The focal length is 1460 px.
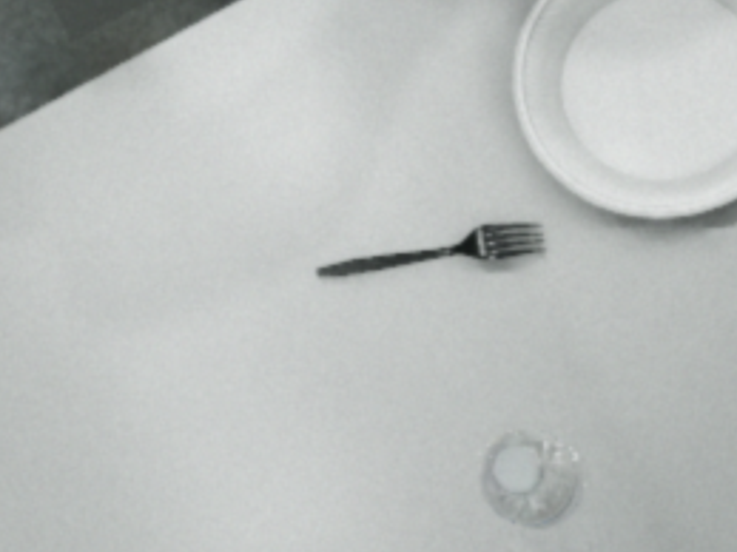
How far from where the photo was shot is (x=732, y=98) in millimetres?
1123

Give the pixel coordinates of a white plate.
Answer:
[601,81]

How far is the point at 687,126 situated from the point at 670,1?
103mm

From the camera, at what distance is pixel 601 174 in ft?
3.674

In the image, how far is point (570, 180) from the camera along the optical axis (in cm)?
111.0

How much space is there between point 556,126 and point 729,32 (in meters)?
0.153

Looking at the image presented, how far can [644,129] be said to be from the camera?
1131mm

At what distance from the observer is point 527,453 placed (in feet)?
2.984

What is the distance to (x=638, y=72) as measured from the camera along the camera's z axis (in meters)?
1.140

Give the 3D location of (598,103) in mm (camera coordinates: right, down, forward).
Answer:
(180, -135, 1141)

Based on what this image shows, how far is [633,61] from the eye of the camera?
1142mm

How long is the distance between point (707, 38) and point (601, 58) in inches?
3.22

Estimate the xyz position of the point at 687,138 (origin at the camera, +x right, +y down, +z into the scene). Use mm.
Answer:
(245, -106, 1124)

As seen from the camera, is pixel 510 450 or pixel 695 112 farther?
pixel 695 112

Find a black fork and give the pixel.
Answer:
(482, 234)

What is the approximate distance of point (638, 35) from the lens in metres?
1.145

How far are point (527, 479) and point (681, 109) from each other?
36.6 cm

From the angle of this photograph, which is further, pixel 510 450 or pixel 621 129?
pixel 621 129
